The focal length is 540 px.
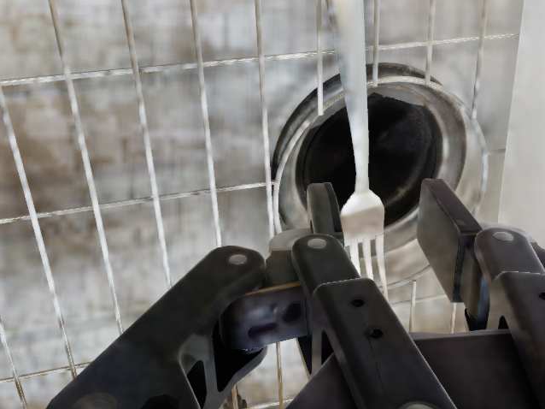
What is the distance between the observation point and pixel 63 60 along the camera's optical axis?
0.215 m

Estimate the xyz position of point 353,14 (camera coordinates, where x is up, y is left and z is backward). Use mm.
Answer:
(79, -34, -225)

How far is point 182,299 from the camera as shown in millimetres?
106

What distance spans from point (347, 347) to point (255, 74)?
204mm

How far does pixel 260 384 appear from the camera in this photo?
0.350 meters

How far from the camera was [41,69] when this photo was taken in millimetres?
244

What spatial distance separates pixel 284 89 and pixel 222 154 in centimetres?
4.7

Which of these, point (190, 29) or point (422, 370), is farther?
point (190, 29)

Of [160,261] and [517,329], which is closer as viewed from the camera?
[517,329]

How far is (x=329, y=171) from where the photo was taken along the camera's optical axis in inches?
12.04

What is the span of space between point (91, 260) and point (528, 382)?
0.806ft

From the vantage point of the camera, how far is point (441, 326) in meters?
0.368

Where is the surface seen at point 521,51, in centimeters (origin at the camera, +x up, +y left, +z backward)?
(6.9, -11.3, -24.5)

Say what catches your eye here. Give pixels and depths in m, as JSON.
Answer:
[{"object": "fork", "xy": [367, 214], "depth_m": 0.269}, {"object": "metal sink grid", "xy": [291, 144], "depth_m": 0.255}]

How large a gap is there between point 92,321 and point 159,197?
101mm

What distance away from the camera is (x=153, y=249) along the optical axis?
0.296 m

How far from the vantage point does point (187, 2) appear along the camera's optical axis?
247mm
